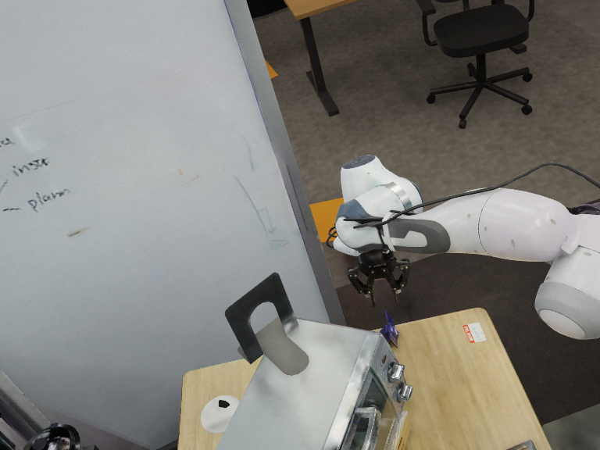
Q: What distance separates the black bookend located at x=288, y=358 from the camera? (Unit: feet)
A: 3.7 feet.
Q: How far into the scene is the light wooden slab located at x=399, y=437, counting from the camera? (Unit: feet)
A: 3.8 feet.
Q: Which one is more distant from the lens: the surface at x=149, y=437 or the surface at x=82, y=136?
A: The surface at x=149, y=437.
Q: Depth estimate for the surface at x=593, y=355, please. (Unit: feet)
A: 7.6 feet.
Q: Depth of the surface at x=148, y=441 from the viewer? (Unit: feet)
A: 7.2 feet.
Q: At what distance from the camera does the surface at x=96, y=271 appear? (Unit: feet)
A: 5.7 feet.
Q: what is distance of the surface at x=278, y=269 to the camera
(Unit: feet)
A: 6.5 feet.
